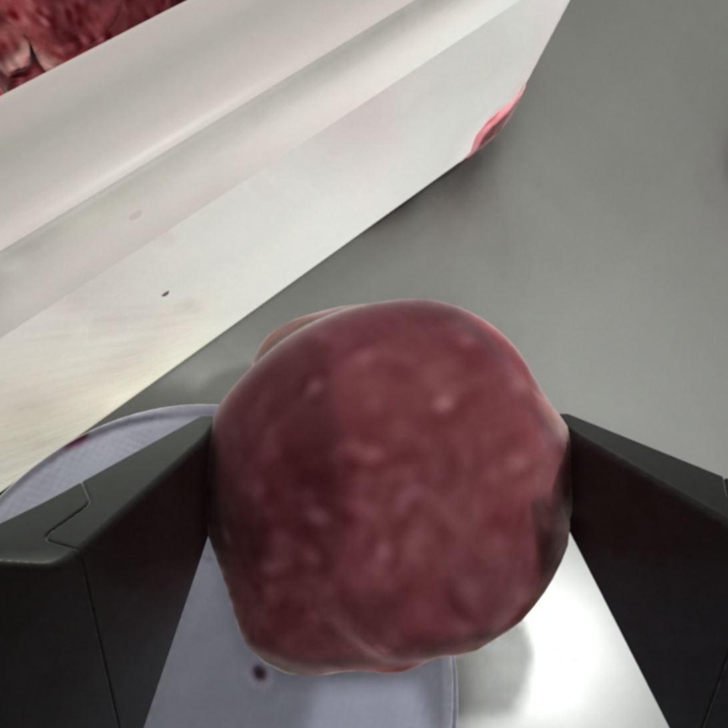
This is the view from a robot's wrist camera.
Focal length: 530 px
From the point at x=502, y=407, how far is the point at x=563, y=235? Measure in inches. 6.6 inches.
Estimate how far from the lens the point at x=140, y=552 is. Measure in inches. 2.8 inches.
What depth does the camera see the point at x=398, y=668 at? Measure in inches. 3.7 inches.
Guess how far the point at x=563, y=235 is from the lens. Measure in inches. 9.1 inches.
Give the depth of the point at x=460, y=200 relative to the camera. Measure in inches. 9.3 inches.
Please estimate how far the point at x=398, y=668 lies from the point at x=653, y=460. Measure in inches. 2.2 inches.
